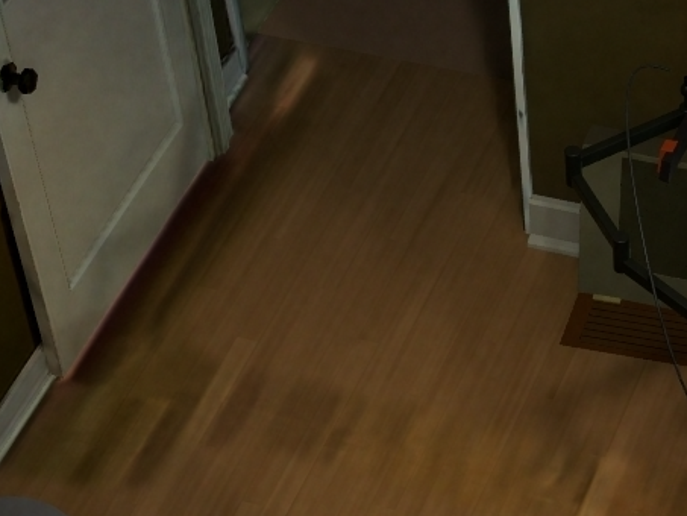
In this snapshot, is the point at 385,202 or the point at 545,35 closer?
the point at 545,35

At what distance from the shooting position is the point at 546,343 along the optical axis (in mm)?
5969

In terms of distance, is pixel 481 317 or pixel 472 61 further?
pixel 472 61

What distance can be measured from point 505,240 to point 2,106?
1.409m

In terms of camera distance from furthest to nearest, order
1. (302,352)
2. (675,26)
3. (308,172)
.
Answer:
(308,172) > (302,352) > (675,26)

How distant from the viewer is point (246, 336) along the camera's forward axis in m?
6.089

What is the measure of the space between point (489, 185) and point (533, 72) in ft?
1.880

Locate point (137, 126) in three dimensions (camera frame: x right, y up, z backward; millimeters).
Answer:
(-504, 321, -6148)

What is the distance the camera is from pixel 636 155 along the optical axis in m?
5.824

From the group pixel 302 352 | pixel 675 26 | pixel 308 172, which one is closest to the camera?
pixel 675 26

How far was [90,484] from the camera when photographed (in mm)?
5793

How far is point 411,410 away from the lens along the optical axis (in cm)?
585.8

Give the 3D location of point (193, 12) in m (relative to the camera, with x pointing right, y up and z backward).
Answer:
(-0.374, 0.609, -6.252)

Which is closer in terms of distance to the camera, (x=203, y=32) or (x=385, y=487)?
(x=385, y=487)

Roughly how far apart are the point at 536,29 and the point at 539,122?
0.284 m

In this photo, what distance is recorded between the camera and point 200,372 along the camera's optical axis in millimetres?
6016

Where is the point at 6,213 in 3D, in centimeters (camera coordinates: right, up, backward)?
(-76.4, 10.2, -571.2)

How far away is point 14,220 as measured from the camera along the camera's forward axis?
5.678 metres

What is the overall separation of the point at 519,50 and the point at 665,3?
40.5cm

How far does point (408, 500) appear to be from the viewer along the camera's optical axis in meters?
5.662

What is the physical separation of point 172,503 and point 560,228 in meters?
1.200

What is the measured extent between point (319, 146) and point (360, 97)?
8.39 inches

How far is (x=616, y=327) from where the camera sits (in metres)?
5.982
